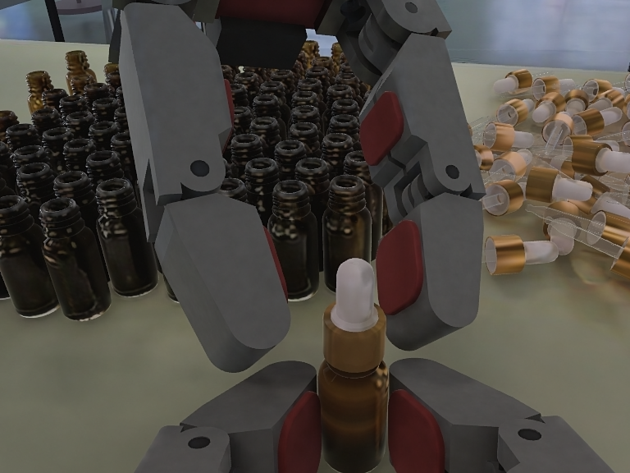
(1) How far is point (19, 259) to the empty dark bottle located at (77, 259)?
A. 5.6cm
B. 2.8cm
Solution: B
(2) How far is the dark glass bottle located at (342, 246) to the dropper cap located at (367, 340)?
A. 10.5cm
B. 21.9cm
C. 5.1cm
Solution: A
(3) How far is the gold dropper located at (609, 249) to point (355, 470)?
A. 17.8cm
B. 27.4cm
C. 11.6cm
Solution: A
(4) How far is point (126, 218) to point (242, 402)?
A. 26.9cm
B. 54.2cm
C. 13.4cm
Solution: C
